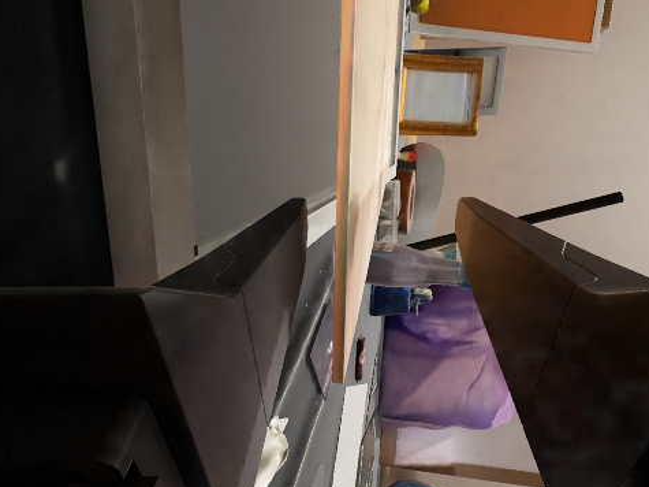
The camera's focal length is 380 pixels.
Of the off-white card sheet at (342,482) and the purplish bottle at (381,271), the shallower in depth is the purplish bottle.
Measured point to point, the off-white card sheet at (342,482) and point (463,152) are 42.2 inches apart.
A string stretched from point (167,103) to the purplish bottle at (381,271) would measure 12.8 inches.
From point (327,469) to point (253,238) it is 20.7 inches.
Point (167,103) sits 5.3 inches from the camera.
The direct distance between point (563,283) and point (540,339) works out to 0.5 inches.
